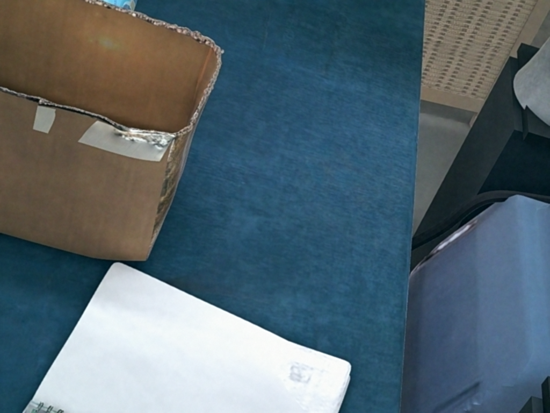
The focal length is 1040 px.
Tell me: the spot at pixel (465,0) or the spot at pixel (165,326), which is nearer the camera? spot at pixel (165,326)
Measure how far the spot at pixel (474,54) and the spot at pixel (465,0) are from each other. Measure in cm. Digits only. 14.2
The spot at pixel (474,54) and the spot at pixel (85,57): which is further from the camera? spot at pixel (474,54)
